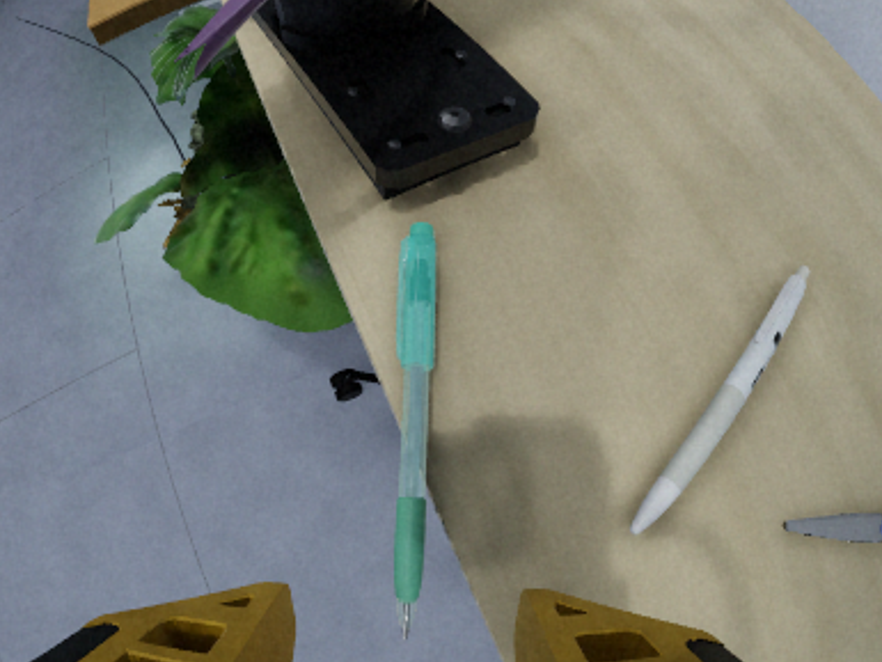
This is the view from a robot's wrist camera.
Which is nearer to the fingers' tips: the green pen at 418,282 or the blue scissors?
the green pen

The white pen at 690,452: how far in front of the fingers, along the direction the hand points, in metres?
approximately 0.065 m

How far does the camera sit from the surface at 608,353, in metres?
approximately 0.169 m

How much must you move, and which ways, to put your fingers on the surface at 844,351, in metres?
0.188 m right, then 0.024 m up, then 0.100 m forward

Looking at the gripper, is the white pen at 690,452 off to its left or its right?
right

How far do the fingertips need to slide left or right to match up with the surface at 830,122, in metres?
0.248 m right

